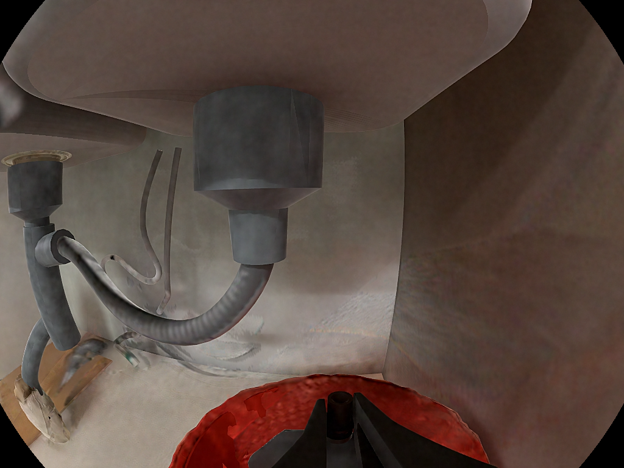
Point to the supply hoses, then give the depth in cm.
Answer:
[158,155], 34.8 cm

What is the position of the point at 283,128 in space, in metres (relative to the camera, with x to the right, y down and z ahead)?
(-0.017, -0.063, 0.136)

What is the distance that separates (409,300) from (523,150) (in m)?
0.33

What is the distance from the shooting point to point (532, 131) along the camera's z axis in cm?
12.3

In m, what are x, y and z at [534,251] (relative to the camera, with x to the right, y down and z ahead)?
(0.171, 0.013, 0.133)

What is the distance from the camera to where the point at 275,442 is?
0.09 m

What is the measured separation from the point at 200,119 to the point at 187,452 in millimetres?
278

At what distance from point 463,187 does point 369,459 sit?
271 mm

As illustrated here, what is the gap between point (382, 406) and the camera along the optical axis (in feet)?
0.78

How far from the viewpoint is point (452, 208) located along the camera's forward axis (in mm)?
268

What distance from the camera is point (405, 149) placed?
42.3 cm

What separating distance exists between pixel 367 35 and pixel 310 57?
0.04 m

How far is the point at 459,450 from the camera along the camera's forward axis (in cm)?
14.2

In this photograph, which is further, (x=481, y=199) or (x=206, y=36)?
(x=481, y=199)

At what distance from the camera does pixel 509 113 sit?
0.15 meters

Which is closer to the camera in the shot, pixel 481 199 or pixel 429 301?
pixel 481 199

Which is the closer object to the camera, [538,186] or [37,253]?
[538,186]

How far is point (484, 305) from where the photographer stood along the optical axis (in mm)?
196
